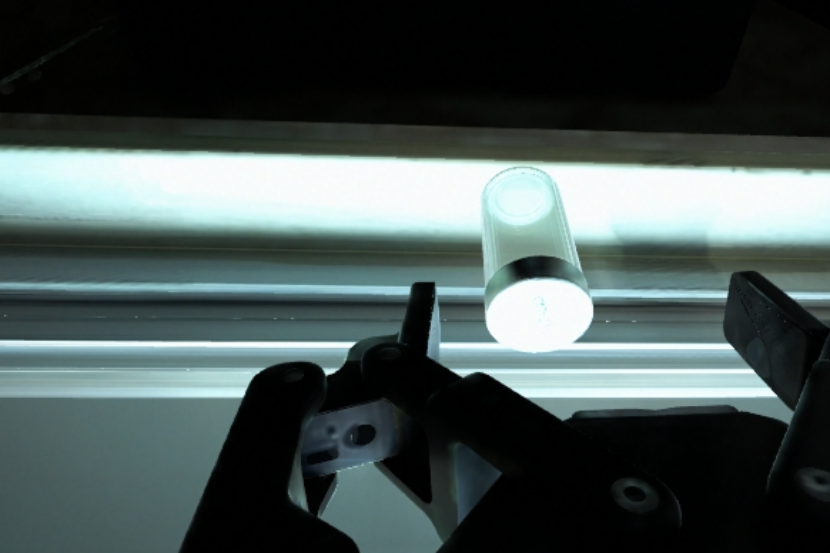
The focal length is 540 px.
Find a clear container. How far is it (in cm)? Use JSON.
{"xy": [516, 208], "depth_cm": 24.5}
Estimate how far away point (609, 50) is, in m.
0.436
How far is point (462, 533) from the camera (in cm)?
7.4
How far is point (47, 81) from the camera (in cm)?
43.1
